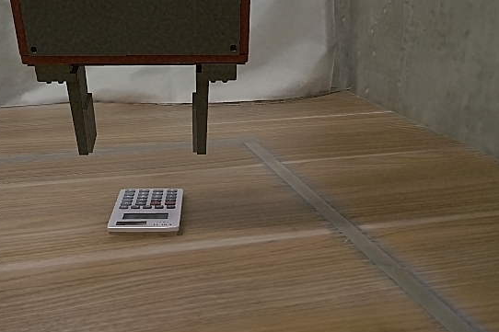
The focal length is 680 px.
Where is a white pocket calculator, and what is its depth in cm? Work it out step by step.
Pixel: (162, 212)
Edge pixels: (112, 211), (180, 211)
Span in pixels = 180 - 112 = 68 px
Physical span ≈ 5.5 cm
Depth = focal length · physical span / span in pixels = 680 · 5.5 / 68 = 55.0 cm
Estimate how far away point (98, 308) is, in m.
0.41
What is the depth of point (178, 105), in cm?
92.9
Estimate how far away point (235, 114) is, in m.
0.88
